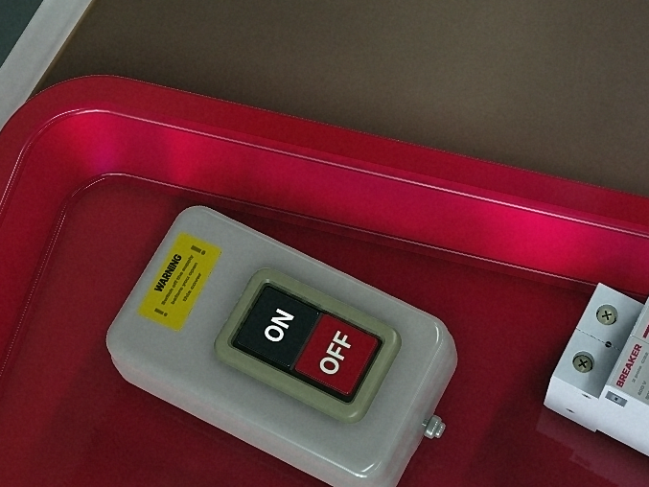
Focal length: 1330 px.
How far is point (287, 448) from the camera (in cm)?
42.0
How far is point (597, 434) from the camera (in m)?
0.466
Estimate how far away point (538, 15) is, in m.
0.530
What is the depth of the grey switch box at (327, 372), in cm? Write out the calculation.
Physical size ≈ 11.0 cm
Edges: (139, 278), (443, 431)
Apparent size = √((443 - 139)² + (431 - 278)²) = 340 px
Distance = focal length · physical size / apparent size = 1330 · 11.0 / 340 = 43.0 cm
